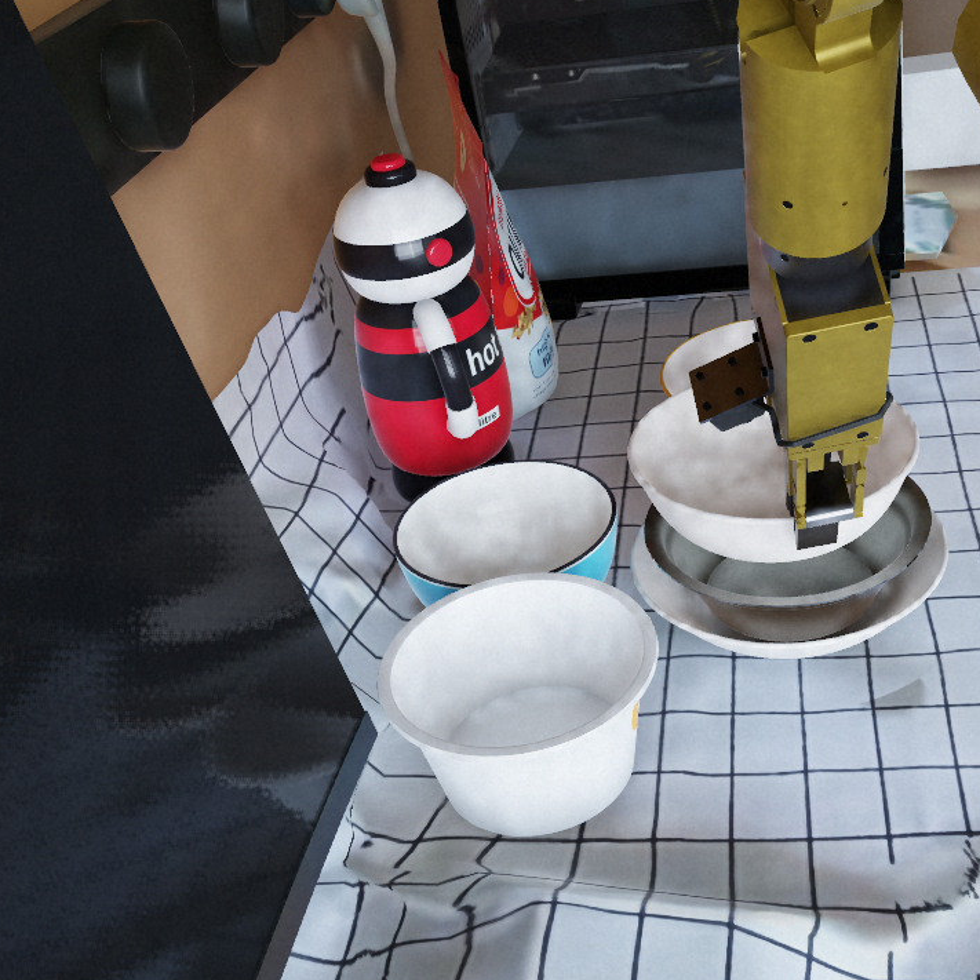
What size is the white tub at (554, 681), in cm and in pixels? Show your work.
Physical size ≈ 13.7 cm
Edge pixels: (432, 770), (644, 611)
Apparent size = √((644 - 432)² + (770 - 611)²) = 265 px
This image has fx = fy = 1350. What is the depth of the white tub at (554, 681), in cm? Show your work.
Distance from the camera = focal length · physical size / apparent size = 1350 · 13.7 / 265 = 69.8 cm
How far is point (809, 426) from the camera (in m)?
0.549
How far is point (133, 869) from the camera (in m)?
0.454
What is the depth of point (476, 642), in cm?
75.7
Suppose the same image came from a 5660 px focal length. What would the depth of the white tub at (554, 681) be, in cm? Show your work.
Distance from the camera = focal length · physical size / apparent size = 5660 · 13.7 / 265 = 292.6 cm
